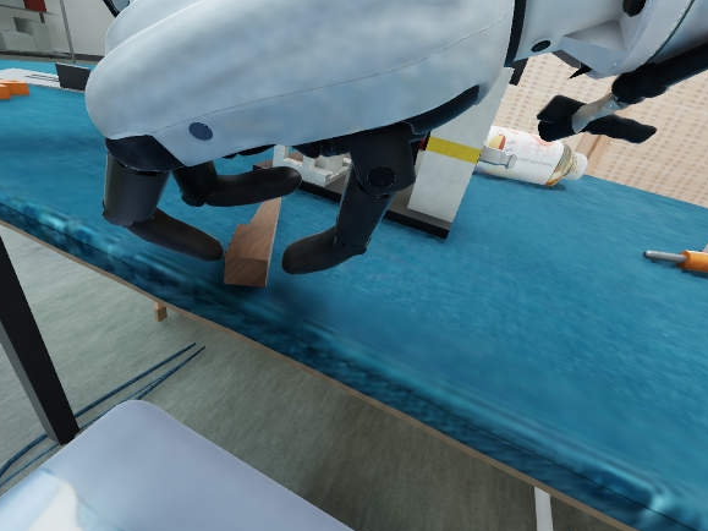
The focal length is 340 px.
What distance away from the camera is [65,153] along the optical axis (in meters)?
0.26

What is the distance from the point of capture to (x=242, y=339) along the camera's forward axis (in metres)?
0.19

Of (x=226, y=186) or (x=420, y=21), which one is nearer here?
(x=420, y=21)

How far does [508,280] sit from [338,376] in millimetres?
140

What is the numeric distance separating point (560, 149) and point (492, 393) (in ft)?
1.48

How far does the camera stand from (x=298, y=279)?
18.1 centimetres

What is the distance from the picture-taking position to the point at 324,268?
0.509 ft

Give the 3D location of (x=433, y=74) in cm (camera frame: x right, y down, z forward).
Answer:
(1.6, -4.0, 7.1)

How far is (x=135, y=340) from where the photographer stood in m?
0.95

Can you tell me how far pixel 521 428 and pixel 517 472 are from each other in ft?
0.13

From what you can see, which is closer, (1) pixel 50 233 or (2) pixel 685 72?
(2) pixel 685 72

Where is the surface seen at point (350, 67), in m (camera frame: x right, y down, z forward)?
(-0.001, -0.040, 0.070)

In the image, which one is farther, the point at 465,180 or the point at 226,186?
the point at 465,180

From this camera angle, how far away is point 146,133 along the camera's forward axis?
84 millimetres

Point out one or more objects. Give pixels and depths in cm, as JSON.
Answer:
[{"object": "orange pin", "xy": [696, 259], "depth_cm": 31.2}]

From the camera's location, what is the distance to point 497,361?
0.16 m

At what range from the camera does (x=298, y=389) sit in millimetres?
935

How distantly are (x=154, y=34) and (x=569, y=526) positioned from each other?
1.11m
